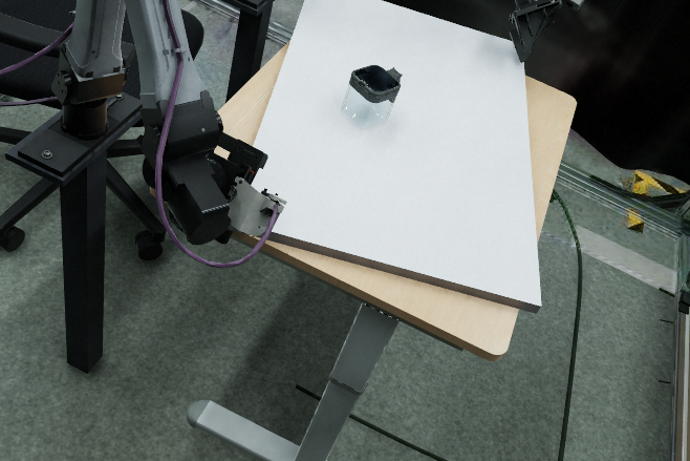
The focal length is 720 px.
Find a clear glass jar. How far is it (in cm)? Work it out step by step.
Location: (368, 113)
Opposite edges: (361, 130), (379, 66)
Apparent size = sqrt((379 - 361)^2 + (130 - 66)^2) = 66 px
Physical size ≈ 12.1 cm
Depth = focal length * physical size / apparent size = 720 * 12.1 / 66 = 132.0 cm
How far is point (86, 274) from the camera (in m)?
1.315
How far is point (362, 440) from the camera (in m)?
1.629
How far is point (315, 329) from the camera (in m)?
1.804
